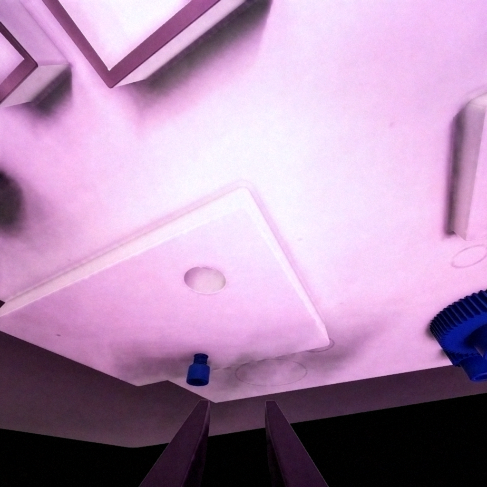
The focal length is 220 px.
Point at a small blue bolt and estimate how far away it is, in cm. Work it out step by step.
Location: (196, 374)
Opposite edges: (188, 368), (210, 370)
Size in the image = √((210 - 188)² + (370 - 368)²) = 22 px
Physical size ≈ 1.3 cm
Distance from the camera = focal length · physical size / size in the image = 220 · 1.3 / 22 = 13.0 cm
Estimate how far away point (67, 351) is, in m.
0.13
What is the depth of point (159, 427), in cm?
36.1
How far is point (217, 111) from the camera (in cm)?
6.4
